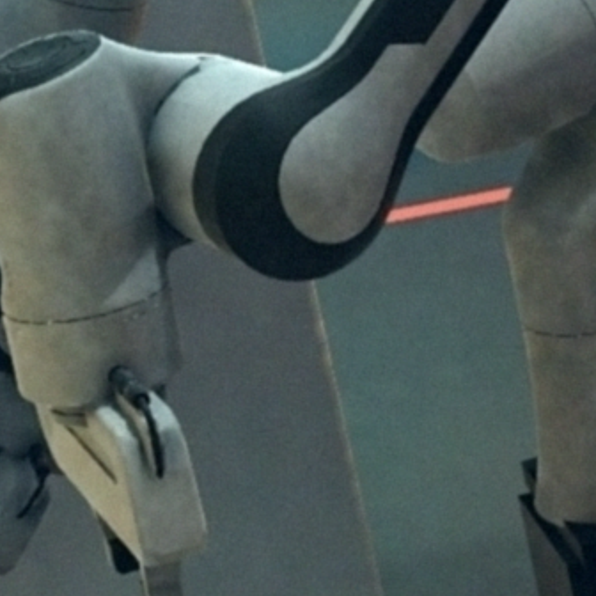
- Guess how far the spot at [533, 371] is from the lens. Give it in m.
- 3.17m
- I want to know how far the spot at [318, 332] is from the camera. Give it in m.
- 4.01m
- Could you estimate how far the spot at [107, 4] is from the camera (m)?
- 3.32m
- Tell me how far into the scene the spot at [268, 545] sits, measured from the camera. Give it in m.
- 4.07m
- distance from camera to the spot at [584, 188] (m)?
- 3.10m
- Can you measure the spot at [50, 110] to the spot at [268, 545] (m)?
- 1.80m
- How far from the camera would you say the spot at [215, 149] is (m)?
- 2.29m
